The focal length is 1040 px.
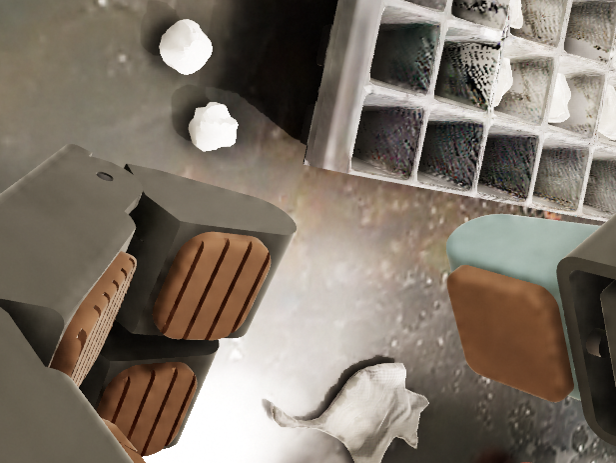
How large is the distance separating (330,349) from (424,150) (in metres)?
0.078

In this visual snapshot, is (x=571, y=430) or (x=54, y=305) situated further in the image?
(x=571, y=430)

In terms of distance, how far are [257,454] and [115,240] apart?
0.246 m

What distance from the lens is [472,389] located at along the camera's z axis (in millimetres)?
419

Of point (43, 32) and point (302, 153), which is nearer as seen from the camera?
point (43, 32)

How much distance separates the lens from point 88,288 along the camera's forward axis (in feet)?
0.388

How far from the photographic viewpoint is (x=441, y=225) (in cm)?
39.5

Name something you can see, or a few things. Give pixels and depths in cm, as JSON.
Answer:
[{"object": "grey paper scrap", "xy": [398, 409], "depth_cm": 38.9}]

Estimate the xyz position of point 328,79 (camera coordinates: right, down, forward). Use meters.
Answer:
(0.006, -0.045, 0.312)

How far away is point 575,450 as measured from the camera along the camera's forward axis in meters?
0.463

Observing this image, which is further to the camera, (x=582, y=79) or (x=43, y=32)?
(x=582, y=79)

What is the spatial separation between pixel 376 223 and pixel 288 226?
0.220 m

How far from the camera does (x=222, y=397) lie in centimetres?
35.1

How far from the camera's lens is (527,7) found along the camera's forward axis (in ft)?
1.206

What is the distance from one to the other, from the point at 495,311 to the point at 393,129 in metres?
0.194

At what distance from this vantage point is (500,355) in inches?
5.95

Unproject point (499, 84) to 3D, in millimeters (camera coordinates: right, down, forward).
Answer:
(67, -51, 362)

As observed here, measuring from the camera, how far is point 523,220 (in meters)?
0.156
